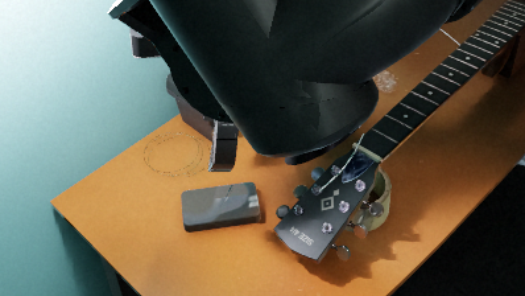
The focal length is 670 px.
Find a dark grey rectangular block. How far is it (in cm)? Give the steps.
Position in the image: (239, 196)
Endpoints: (182, 212), (258, 201)
Size in the image = sqrt((258 - 182)**2 + (212 - 201)**2) = 77 px
Real size ~ 10.5 cm
Distance = focal length * real size / size in the image = 670 * 10.5 / 77 = 91.4 cm
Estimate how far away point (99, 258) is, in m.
1.107
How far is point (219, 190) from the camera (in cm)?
93.6
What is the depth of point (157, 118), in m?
1.062
